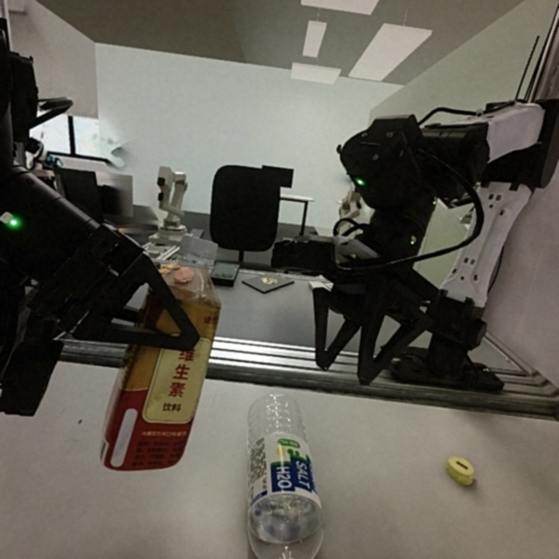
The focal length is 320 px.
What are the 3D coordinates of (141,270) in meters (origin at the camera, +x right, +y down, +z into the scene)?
(-0.089, -0.006, 0.209)

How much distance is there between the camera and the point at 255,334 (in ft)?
2.183

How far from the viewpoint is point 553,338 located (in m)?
0.591

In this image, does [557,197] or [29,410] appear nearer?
[29,410]

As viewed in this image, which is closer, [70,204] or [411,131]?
[70,204]

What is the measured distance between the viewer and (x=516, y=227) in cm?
73.0

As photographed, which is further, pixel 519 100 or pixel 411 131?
pixel 519 100

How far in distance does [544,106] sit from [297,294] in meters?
0.633

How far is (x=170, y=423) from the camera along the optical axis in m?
0.249

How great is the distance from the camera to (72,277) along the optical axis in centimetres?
19.1

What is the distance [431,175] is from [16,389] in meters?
0.391

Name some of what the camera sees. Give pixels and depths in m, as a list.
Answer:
- brown tea bottle (140, 419): 0.238 m
- clear empty bottle (300, 515): 0.271 m
- dark booklet (277, 281): 0.975 m
- black rectangular slab (218, 277): 0.902 m

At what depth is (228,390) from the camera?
507 mm

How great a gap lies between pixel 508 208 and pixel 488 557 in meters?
0.440

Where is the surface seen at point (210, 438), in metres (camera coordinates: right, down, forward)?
(-0.089, 0.205, 0.416)

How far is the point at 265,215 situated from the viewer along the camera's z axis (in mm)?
2195

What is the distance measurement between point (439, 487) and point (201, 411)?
318 millimetres

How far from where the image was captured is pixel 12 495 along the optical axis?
31.9cm
